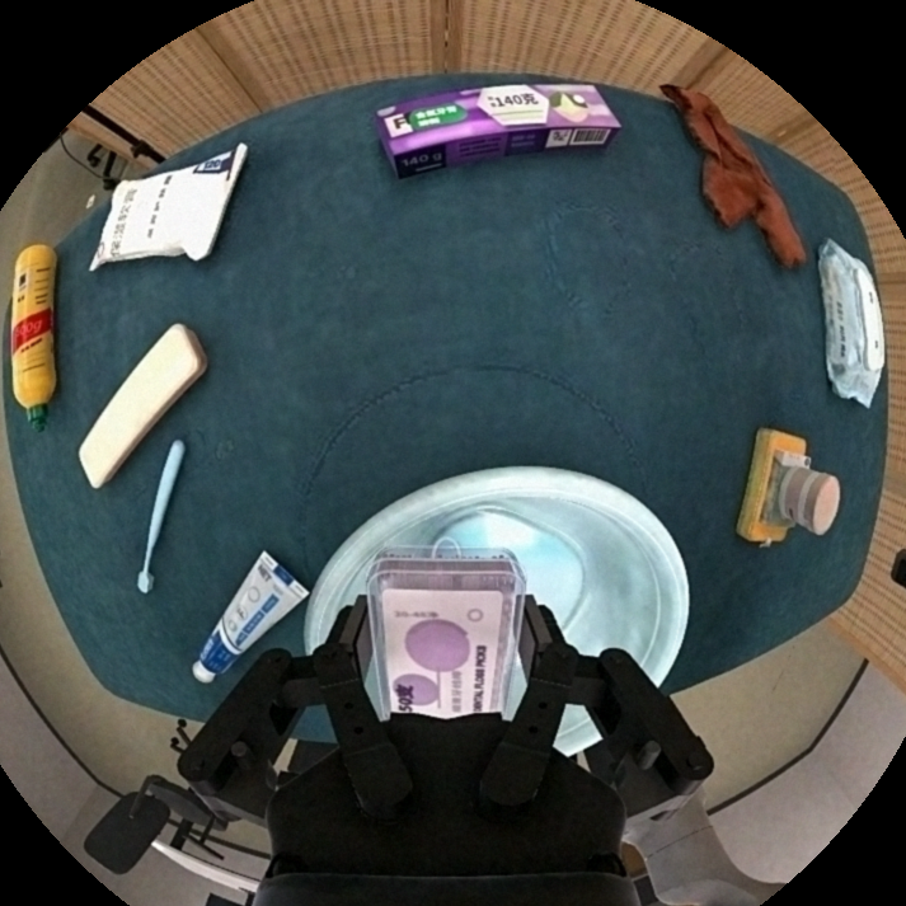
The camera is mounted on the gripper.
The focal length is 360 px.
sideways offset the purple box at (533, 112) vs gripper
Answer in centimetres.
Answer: For the purple box at (533, 112): 6.7 centimeters right.
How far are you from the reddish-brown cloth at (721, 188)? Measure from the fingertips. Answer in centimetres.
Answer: 43.3 centimeters from the fingertips.
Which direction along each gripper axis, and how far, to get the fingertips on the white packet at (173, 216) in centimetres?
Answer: I'd say 23.6 centimeters left, 27.4 centimeters up and 10.5 centimeters forward.
